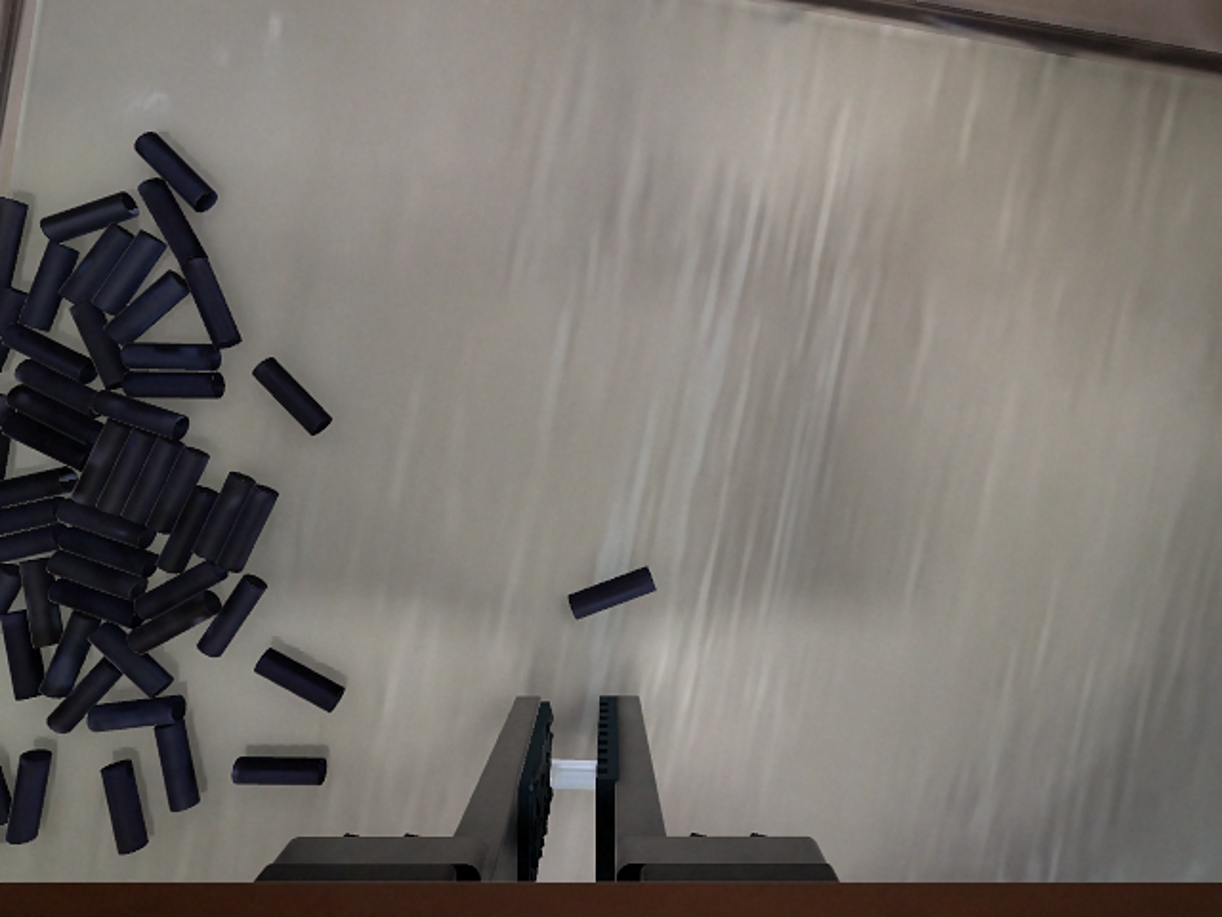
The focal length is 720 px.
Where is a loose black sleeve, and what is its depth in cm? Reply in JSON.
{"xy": [308, 407], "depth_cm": 17.0}
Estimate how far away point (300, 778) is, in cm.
17.2
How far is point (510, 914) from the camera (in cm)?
7.4
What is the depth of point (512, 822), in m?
0.116
